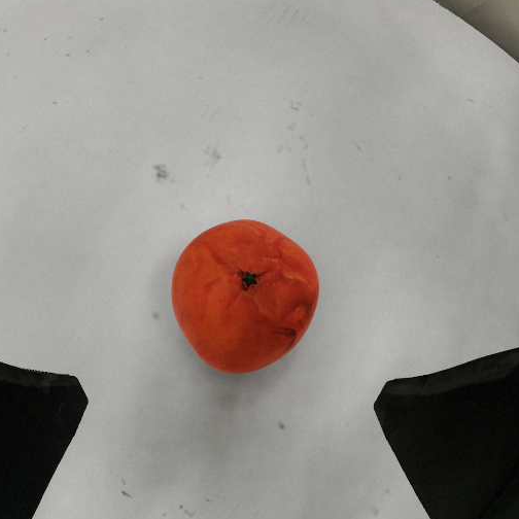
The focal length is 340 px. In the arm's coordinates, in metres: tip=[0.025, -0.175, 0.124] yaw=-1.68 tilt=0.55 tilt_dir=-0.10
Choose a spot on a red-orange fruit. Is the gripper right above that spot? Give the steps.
Red-orange fruit: at (229, 311)
Going straight down, the gripper lands at: (230, 365)
Error right in the picture ≈ -0.001 m
Error up in the picture ≈ 0.021 m
Picture right, in the arm's axes = (cos(yaw), sin(yaw)) = (cos(-1.68), sin(-1.68)) = (-0.109, -0.994)
Picture up, in the arm's axes = (-sin(yaw), cos(yaw)) = (0.994, -0.109)
Move = error right × picture right + error up × picture up = -0.001 × (-0.109, -0.994) + 0.021 × (0.994, -0.109) = (0.021, -0.001) m
New position = tip + move = (0.025, -0.175) + (0.021, -0.001) = (0.046, -0.176) m
Length of the move = √(0.021² + (-0.001)²) = 0.021 m
Lined up (within 0.02 m)? 0.021 ≥ 0.02, so no
